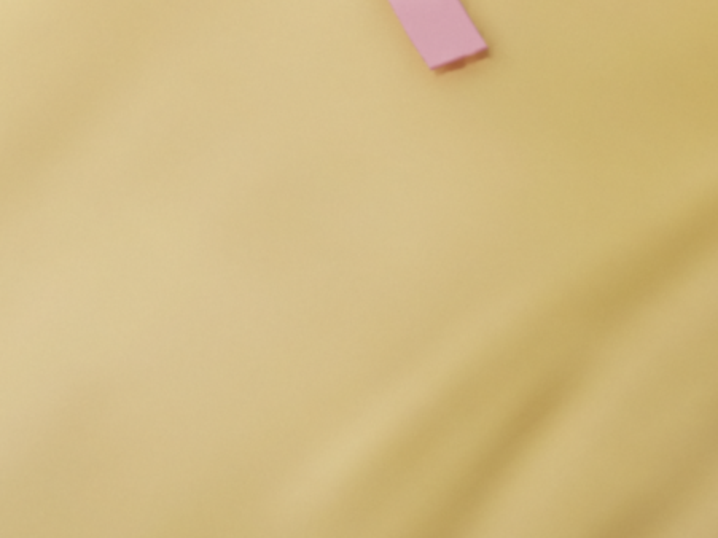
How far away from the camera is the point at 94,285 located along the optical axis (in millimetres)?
644

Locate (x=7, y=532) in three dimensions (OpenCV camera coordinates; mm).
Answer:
(-32, 24, 624)

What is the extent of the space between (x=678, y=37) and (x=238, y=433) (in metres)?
0.06

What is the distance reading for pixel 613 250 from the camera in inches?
25.21

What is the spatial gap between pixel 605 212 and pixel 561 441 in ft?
0.10

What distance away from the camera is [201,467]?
62.7cm

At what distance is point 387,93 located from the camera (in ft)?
2.16

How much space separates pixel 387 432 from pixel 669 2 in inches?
2.40

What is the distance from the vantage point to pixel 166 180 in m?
0.65

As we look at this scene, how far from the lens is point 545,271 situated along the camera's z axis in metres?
0.64

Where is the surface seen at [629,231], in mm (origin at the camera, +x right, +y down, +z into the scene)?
(26, -4, 642)

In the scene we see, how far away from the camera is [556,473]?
2.039ft

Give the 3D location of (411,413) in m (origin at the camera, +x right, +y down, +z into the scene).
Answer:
(0.005, 0.013, 0.629)

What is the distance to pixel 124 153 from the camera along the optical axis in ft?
2.15

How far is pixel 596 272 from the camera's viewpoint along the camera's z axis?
2.095ft
